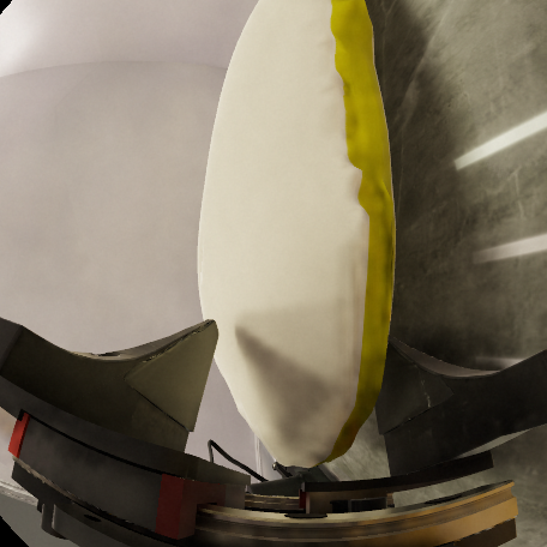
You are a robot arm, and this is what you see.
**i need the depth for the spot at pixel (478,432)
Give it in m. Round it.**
0.04 m.

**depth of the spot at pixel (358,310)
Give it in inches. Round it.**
3 in.

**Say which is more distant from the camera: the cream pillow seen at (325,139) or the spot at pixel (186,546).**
The cream pillow seen at (325,139).

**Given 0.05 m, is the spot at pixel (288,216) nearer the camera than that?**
No.

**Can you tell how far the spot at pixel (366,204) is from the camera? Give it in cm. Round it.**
9 cm.

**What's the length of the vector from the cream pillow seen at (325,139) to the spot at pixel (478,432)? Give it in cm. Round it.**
11 cm.

